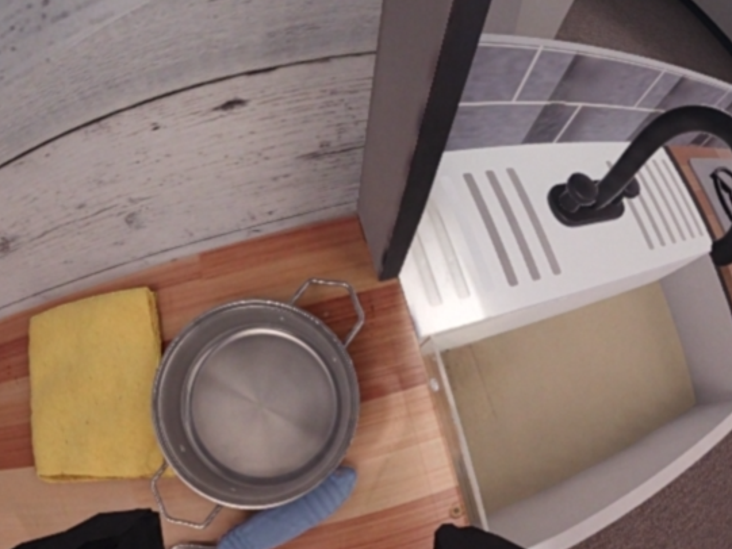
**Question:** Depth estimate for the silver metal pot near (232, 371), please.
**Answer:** I'd estimate 196 millimetres.

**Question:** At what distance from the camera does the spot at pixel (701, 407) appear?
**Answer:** 283 millimetres.

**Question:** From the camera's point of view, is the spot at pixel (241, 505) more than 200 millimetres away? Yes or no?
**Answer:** No.

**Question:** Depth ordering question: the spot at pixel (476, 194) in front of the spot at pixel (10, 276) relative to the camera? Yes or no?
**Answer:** No.

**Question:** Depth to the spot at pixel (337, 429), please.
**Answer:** Depth: 188 millimetres.

